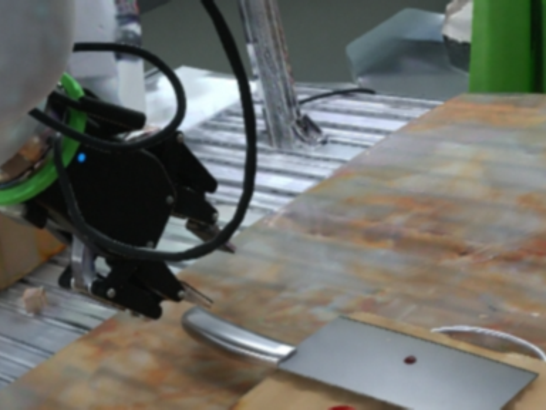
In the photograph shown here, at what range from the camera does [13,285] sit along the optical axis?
45.39 inches

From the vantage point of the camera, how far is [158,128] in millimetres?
787

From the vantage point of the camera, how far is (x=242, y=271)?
108.5cm

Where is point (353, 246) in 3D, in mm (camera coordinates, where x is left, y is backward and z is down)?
(-72, -1085, 37)

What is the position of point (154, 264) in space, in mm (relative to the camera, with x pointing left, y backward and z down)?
(77, -786, 38)

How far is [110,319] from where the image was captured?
1051 millimetres

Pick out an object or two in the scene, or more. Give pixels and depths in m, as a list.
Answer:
- silver kitchen cleaver [404, 358]: 0.867 m

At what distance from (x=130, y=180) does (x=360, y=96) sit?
2.407 ft

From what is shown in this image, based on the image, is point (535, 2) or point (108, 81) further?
point (535, 2)

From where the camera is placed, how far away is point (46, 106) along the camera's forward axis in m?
0.670

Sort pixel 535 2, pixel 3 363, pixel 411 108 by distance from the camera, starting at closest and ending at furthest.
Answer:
pixel 3 363
pixel 411 108
pixel 535 2

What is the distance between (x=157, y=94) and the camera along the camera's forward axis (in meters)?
1.588

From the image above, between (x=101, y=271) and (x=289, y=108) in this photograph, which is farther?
(x=289, y=108)

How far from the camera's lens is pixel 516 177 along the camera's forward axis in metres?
1.150

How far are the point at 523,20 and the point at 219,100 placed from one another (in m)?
1.125

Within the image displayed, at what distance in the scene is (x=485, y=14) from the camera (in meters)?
2.493

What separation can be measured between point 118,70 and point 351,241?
1.254 feet

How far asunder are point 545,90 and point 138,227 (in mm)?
1757
